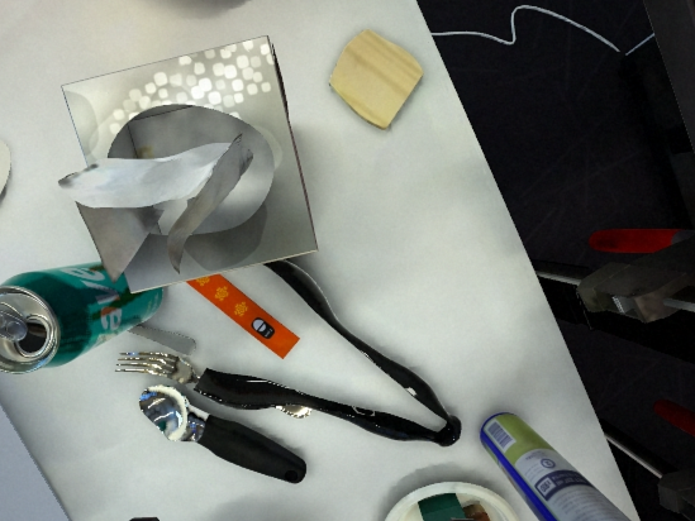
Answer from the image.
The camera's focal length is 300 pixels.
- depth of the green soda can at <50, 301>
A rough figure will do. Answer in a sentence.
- The image puts the green soda can at <50, 301> at a depth of 0.16 m.
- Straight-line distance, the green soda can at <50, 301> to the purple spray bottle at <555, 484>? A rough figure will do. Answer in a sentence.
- The vector from the green soda can at <50, 301> to the purple spray bottle at <555, 484> has a length of 0.38 m.
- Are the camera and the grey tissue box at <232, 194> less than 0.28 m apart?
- yes
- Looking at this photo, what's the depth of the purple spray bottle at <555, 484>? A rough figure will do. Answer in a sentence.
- From where the picture was taken, the purple spray bottle at <555, 484> is about 0.25 m away.
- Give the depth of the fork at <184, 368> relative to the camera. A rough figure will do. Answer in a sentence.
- In this image, the depth of the fork at <184, 368> is roughly 0.28 m.
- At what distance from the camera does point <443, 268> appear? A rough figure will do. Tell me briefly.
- Point <443, 268> appears at a camera distance of 0.31 m.
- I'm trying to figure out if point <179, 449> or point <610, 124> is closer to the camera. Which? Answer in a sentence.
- When point <179, 449> and point <610, 124> are compared by distance to the camera, the closer is point <179, 449>.
